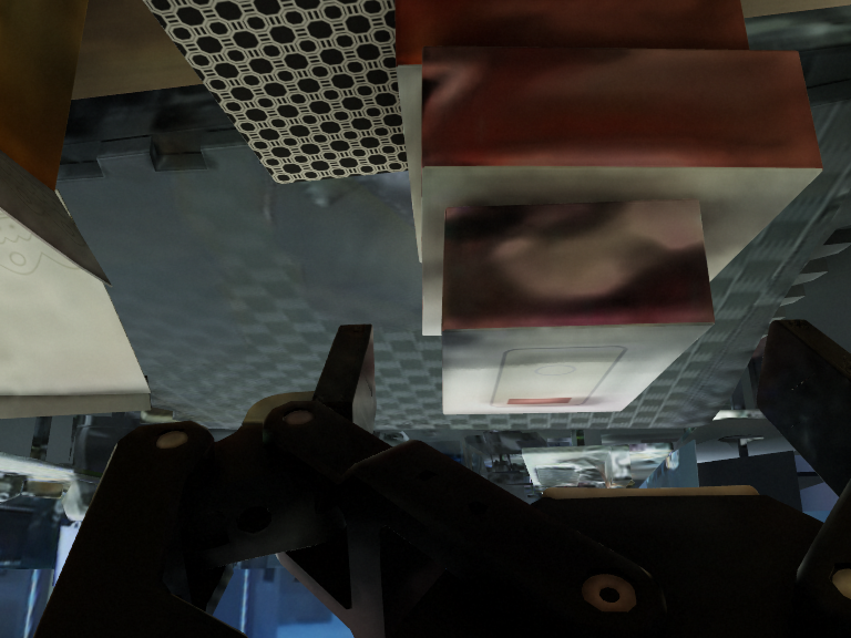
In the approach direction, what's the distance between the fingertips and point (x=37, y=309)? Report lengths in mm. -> 42
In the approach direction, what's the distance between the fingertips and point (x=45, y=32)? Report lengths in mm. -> 46
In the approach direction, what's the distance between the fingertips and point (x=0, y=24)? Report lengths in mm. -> 30
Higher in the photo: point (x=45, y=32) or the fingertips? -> point (x=45, y=32)
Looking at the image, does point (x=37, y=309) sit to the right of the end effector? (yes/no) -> no
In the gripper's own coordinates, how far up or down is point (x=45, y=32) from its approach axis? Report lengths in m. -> up 0.066
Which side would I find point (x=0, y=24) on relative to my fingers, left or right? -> left
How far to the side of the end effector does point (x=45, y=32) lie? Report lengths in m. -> left 0.130
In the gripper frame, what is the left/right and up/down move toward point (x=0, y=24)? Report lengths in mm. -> left 132, up 68
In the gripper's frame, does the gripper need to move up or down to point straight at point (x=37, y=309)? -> down
